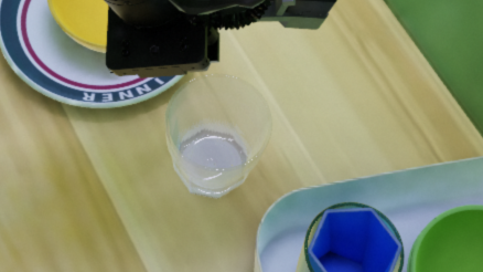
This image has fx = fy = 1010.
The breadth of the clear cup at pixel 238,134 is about 8.9 centimetres.
